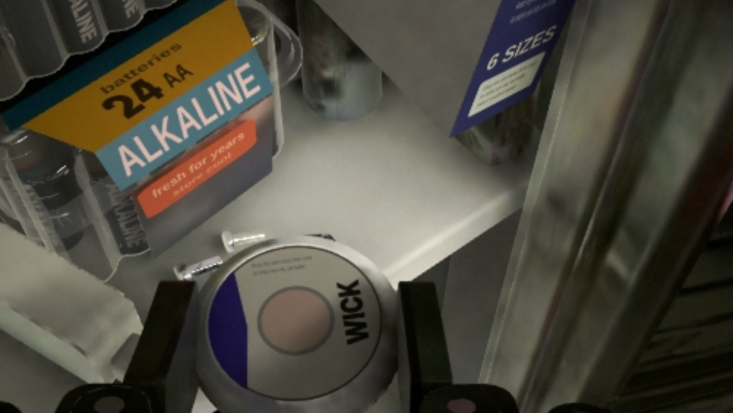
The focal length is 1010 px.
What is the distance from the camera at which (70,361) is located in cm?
23.4

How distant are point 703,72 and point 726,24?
0.013 metres

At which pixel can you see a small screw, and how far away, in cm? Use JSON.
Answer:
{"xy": [227, 240], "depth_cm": 25.9}

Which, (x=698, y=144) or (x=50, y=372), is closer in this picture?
(x=698, y=144)

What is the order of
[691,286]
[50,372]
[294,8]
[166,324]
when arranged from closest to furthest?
1. [166,324]
2. [50,372]
3. [294,8]
4. [691,286]

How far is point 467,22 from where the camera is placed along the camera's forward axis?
207mm

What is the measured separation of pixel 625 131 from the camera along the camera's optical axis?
0.745 feet

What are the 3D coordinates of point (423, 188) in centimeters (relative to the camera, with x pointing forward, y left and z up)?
(27.6, -1.6, 0.5)

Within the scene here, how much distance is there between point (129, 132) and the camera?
220 millimetres

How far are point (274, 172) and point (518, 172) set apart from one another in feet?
0.221

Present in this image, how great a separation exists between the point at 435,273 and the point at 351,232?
0.158 metres

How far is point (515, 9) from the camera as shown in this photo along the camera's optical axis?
204 millimetres

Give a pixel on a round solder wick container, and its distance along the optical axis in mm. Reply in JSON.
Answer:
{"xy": [280, 355], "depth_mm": 196}

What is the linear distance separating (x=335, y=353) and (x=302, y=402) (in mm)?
12

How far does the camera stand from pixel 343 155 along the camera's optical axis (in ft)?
0.922

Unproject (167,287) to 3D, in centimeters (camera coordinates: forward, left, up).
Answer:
(19.2, 3.8, -1.6)

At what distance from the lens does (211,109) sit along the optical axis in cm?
22.9

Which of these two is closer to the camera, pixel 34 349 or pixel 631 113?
pixel 631 113

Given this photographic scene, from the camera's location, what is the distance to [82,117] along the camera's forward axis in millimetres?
221
